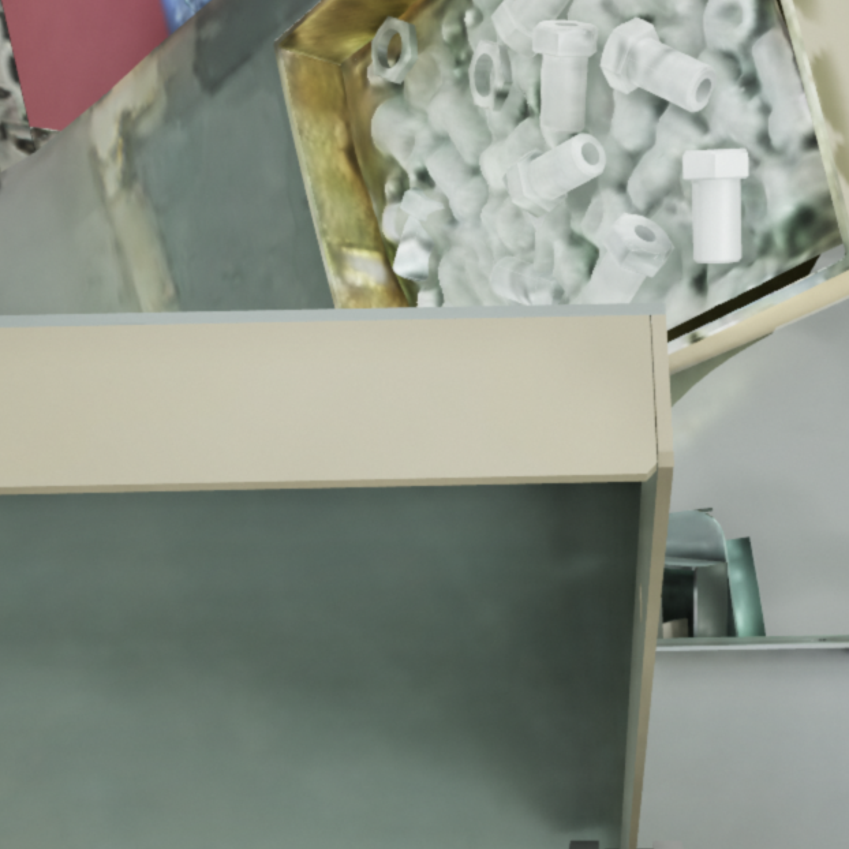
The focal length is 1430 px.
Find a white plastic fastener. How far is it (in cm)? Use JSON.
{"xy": [714, 205], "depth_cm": 32.2}
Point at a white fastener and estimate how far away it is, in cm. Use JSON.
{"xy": [623, 266], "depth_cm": 33.5}
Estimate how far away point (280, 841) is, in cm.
21.5
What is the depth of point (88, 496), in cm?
11.8
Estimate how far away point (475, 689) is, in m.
0.160
